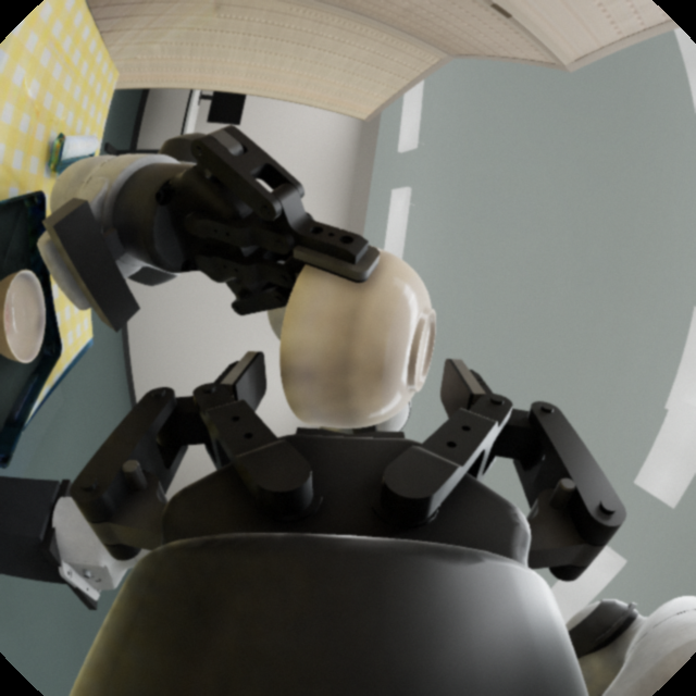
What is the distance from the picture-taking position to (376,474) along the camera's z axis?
0.07 metres

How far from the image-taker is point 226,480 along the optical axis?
2.61 inches

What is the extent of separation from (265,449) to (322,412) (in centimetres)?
9.4

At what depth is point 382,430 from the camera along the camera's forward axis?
457 mm

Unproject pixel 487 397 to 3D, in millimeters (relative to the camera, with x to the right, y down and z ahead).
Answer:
(49, 17, 104)

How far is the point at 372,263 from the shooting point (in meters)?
0.14

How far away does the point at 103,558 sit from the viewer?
0.32m

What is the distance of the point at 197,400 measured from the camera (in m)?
0.10

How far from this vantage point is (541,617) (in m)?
0.02

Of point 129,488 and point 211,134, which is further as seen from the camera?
point 211,134

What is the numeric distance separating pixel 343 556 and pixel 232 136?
169mm

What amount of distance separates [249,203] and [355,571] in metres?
0.15

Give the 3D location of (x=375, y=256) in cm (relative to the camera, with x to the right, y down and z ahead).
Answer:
(1.3, -4.4, 14.7)

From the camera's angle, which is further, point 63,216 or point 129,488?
point 63,216

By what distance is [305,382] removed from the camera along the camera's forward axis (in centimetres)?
14.9

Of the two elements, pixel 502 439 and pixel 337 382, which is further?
pixel 337 382

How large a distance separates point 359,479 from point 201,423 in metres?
0.06

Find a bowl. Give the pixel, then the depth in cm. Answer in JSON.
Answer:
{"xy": [375, 347], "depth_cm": 14.2}
